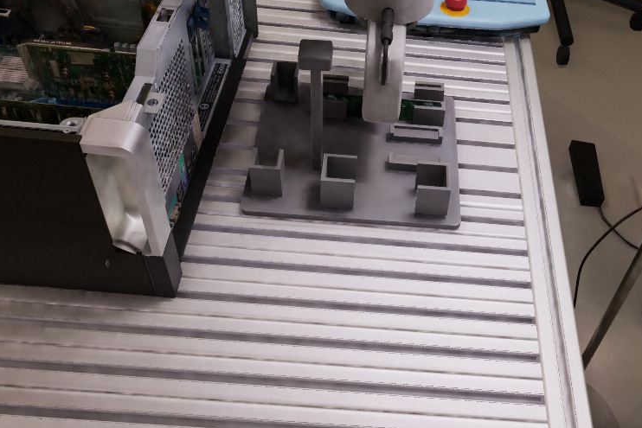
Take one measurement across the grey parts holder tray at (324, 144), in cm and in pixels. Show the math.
Real size ≈ 22.0 cm
Opposite edges: (257, 125), (456, 139)
Size in pixels = √((456 − 257)² + (139 − 125)²) = 199 px
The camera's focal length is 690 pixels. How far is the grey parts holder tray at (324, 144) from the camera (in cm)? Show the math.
Distance from the camera = focal length × real size / size in pixels = 690 × 22.0 / 199 = 76.3 cm
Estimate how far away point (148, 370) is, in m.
0.575
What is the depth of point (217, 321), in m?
0.600
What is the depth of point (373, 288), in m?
0.637
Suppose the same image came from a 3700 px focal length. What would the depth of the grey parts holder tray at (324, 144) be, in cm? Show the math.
Distance from the camera = focal length × real size / size in pixels = 3700 × 22.0 / 199 = 409.0 cm
